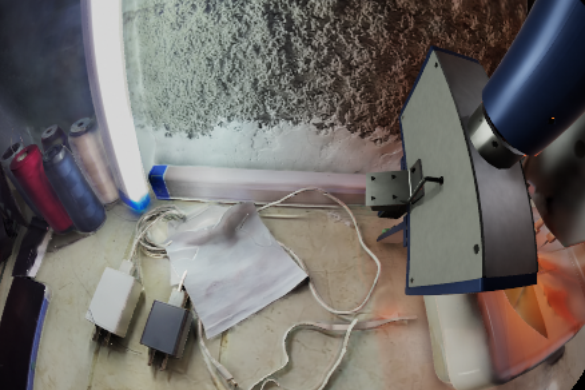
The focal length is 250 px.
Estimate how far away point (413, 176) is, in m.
0.160
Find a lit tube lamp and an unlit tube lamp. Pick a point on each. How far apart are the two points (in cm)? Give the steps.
Lit tube lamp: pixel (94, 28), depth: about 14.1 cm
Unlit tube lamp: pixel (199, 184), depth: about 27.7 cm
Difference across the image: about 14.4 cm
Depth difference = 27.7 - 14.1 = 13.6 cm
Distance = sqrt(difference across the image^2 + depth difference^2) = sqrt(14.4^2 + 13.6^2) = 19.8 cm
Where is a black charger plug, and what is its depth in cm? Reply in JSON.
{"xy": [160, 321], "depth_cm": 17.2}
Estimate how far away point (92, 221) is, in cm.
24.0
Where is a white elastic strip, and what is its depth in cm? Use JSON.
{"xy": [367, 326], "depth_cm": 19.2}
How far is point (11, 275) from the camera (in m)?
0.175
